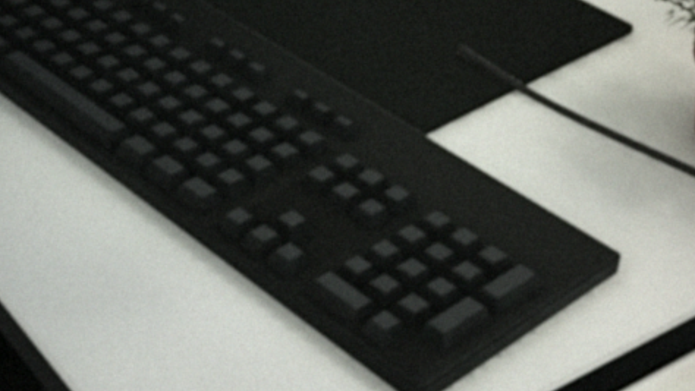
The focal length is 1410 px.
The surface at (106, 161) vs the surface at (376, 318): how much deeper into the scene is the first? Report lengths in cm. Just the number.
11.2

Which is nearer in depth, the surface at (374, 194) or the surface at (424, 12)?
surface at (374, 194)

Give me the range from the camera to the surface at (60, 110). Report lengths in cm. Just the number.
81.6

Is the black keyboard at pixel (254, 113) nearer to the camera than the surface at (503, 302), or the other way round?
surface at (503, 302)

